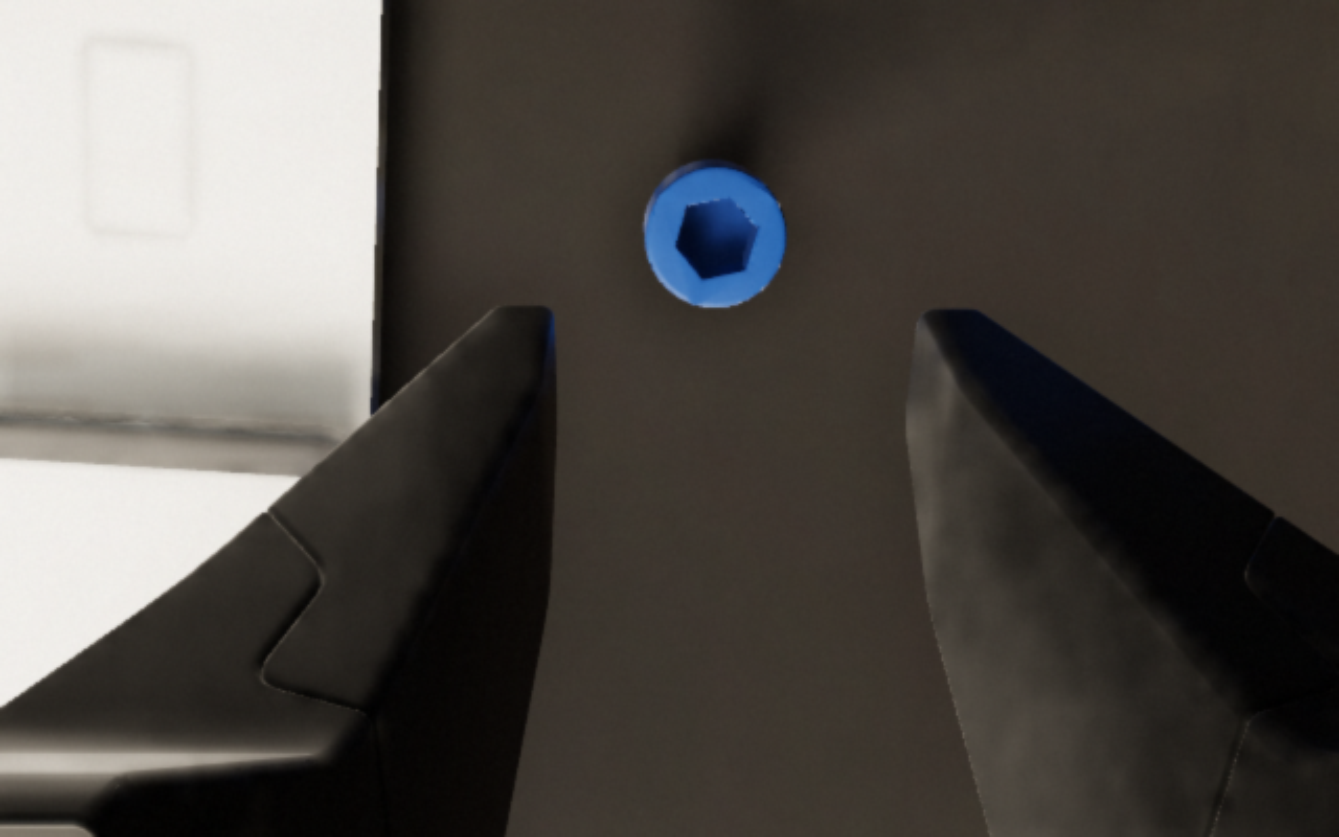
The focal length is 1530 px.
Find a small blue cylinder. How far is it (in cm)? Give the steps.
Position in the image: (716, 245)
Edges: (715, 159), (715, 307)
Size in pixels = 307 - 159 = 148 px
Actual size: about 1.3 cm
Depth = focal length * actual size / size in pixels = 1530 * 1.3 / 148 = 13.4 cm
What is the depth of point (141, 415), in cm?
16.1
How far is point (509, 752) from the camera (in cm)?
9.4
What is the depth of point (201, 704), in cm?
6.2
